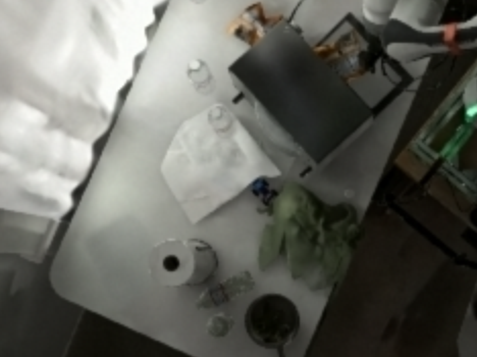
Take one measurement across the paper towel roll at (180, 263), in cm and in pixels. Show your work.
Real size ≈ 11.0 cm
Endpoints: (180, 241), (180, 285)
Size in pixels = 285 - 241 = 44 px
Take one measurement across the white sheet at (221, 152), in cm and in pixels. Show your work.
Real size ≈ 27.4 cm
Endpoints: (201, 112), (241, 191)
Size in pixels = sqrt((241 - 201)^2 + (191 - 112)^2) = 89 px
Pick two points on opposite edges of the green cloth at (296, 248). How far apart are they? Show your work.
Real size ≈ 27.0 cm
Endpoints: (263, 232), (346, 272)
Size in pixels = sqrt((346 - 263)^2 + (272 - 232)^2) = 92 px
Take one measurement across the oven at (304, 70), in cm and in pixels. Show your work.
Real size ≈ 36.8 cm
Endpoints: (268, 30), (361, 132)
Size in pixels = sqrt((361 - 268)^2 + (132 - 30)^2) = 138 px
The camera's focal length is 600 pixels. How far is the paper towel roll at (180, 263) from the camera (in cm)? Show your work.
Distance from the camera = focal length * real size / size in pixels = 600 * 11.0 / 44 = 150.0 cm
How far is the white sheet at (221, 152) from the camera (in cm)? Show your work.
Distance from the camera = focal length * real size / size in pixels = 600 * 27.4 / 89 = 184.7 cm
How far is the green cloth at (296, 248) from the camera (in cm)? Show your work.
Distance from the camera = focal length * real size / size in pixels = 600 * 27.0 / 92 = 176.1 cm
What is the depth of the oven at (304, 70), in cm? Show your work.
Distance from the camera = focal length * real size / size in pixels = 600 * 36.8 / 138 = 160.0 cm
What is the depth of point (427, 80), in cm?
254.9
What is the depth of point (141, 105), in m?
1.822
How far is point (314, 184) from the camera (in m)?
1.791
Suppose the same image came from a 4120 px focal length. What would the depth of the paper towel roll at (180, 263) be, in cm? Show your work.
Distance from the camera = focal length * real size / size in pixels = 4120 * 11.0 / 44 = 1030.0 cm
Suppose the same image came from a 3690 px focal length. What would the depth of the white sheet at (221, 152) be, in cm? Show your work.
Distance from the camera = focal length * real size / size in pixels = 3690 * 27.4 / 89 = 1136.0 cm
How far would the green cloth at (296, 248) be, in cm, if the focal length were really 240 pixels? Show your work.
Distance from the camera = focal length * real size / size in pixels = 240 * 27.0 / 92 = 70.4 cm
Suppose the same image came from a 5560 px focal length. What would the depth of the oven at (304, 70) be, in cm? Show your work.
Distance from the camera = focal length * real size / size in pixels = 5560 * 36.8 / 138 = 1482.7 cm
